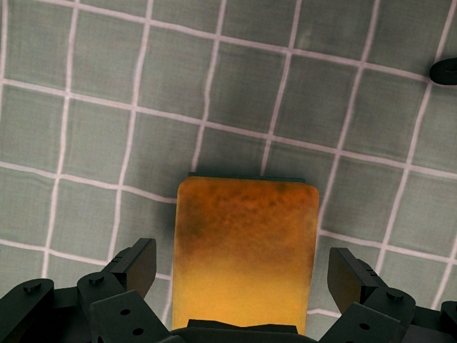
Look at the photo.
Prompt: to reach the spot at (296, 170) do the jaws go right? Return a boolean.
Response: True

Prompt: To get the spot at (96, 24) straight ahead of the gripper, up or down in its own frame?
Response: Up

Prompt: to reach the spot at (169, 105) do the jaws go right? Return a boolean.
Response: False

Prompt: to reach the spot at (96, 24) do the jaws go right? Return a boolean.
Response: False

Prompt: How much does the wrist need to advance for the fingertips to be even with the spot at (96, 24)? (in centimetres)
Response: 2.2 centimetres

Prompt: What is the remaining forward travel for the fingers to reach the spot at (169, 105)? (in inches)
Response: 0.9 inches

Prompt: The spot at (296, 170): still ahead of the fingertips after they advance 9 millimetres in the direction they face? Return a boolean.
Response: True

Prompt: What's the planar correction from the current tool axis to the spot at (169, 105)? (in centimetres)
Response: 4.1 centimetres to the left and 7.7 centimetres up

